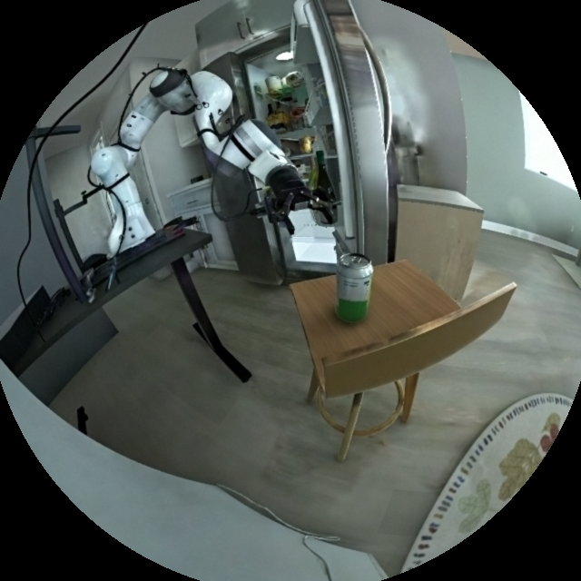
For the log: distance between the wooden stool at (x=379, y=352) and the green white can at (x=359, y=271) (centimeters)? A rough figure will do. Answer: 17
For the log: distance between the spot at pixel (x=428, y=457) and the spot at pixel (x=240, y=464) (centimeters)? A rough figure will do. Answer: 74
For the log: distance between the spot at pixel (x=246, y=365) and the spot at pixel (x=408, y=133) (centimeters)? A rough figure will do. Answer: 193
